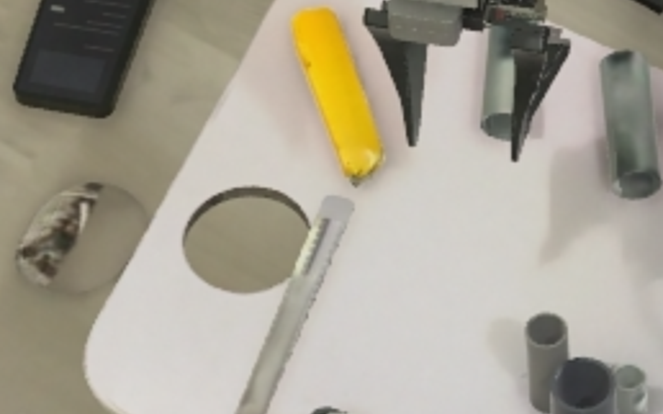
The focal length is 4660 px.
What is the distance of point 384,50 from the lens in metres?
2.78

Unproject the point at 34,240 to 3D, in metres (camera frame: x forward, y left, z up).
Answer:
(3.351, 0.214, -0.024)

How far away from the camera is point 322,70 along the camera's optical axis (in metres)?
3.09

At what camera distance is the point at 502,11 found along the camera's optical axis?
2.73 metres

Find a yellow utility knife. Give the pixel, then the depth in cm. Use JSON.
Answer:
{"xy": [340, 75], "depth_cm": 308.7}

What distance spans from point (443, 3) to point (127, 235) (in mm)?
710

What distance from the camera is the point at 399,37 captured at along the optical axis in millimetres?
2696

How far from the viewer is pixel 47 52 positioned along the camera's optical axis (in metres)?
3.44

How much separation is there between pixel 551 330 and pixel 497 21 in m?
0.26

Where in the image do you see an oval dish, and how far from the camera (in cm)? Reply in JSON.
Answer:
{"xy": [93, 240], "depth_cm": 334.1}

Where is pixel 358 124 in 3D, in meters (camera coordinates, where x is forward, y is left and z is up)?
(3.063, -0.018, 0.054)

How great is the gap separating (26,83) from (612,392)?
709 mm

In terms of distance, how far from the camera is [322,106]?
3075 millimetres

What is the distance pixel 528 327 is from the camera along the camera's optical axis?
2890 millimetres

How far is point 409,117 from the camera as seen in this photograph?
2.81 m
